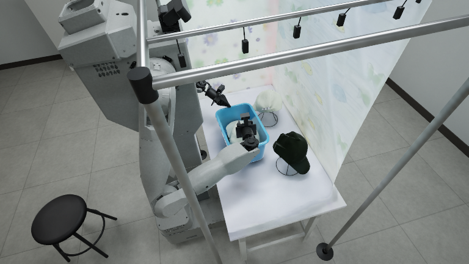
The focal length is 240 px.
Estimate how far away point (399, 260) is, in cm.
166.8
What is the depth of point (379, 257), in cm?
168.7
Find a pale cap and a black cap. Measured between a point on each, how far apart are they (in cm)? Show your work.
Pale cap: pixel (264, 98), depth ≈ 139.7 cm
Black cap: pixel (292, 148), depth ≈ 117.3 cm
Offset in the image plane ≈ 29.8 cm
Depth offset = 139.7 - 117.3 = 22.4 cm
Straight-line distance = √(offset in the image plane² + depth offset²) = √(29.8² + 22.4²) = 37.3 cm
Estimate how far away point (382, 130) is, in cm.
242.3
